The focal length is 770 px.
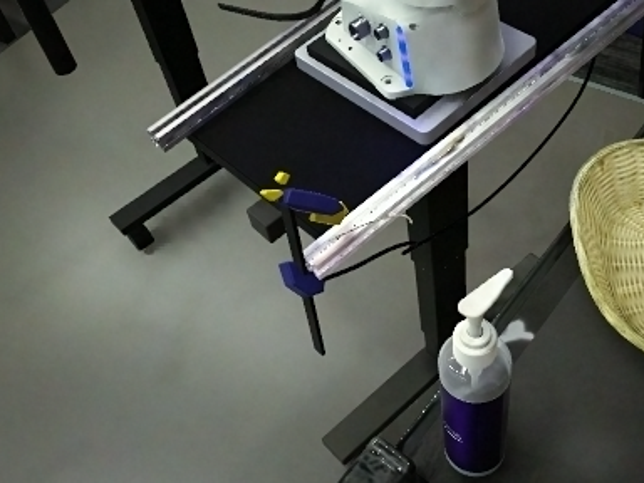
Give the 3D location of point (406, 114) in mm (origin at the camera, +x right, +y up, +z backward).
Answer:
(95, 142, -866)

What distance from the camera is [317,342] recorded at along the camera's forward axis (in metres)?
0.91

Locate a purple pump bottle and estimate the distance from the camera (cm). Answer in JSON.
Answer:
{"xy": [473, 418], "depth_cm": 50.7}

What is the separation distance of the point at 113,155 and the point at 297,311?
0.76 meters

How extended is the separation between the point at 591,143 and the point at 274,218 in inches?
48.48

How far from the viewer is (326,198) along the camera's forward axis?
688 millimetres

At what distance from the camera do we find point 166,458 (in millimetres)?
1534

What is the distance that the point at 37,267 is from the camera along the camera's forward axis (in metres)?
1.90

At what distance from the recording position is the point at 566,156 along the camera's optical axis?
1850 millimetres

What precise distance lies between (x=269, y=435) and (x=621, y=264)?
994 millimetres

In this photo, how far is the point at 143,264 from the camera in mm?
1850

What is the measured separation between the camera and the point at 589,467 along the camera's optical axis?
580 millimetres

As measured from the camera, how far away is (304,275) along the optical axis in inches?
30.79

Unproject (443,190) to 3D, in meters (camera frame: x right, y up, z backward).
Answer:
(0.171, 0.072, -1.081)

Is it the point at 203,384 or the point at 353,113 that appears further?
the point at 203,384

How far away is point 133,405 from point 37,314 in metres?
0.37

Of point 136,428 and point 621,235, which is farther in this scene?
point 136,428

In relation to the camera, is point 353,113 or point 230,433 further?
point 230,433
